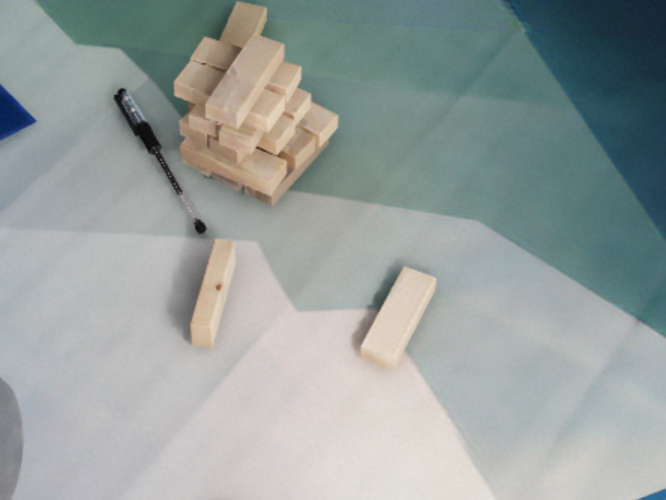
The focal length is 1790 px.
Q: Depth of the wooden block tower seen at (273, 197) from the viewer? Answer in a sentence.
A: The camera sees the wooden block tower seen at (273, 197) at a depth of 1.28m.
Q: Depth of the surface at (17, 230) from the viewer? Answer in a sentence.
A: The camera sees the surface at (17, 230) at a depth of 1.27m.
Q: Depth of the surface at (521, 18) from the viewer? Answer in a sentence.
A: The camera sees the surface at (521, 18) at a depth of 1.42m.
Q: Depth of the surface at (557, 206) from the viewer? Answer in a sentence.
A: The camera sees the surface at (557, 206) at a depth of 1.30m.
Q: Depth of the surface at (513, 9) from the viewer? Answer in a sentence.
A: The camera sees the surface at (513, 9) at a depth of 1.42m.
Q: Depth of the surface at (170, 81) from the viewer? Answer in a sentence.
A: The camera sees the surface at (170, 81) at a depth of 1.37m.
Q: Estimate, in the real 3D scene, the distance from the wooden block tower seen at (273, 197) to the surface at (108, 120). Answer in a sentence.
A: The segment joining the wooden block tower seen at (273, 197) and the surface at (108, 120) has a length of 0.15m.
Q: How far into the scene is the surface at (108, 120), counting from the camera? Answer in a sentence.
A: The surface at (108, 120) is at a depth of 1.34m.
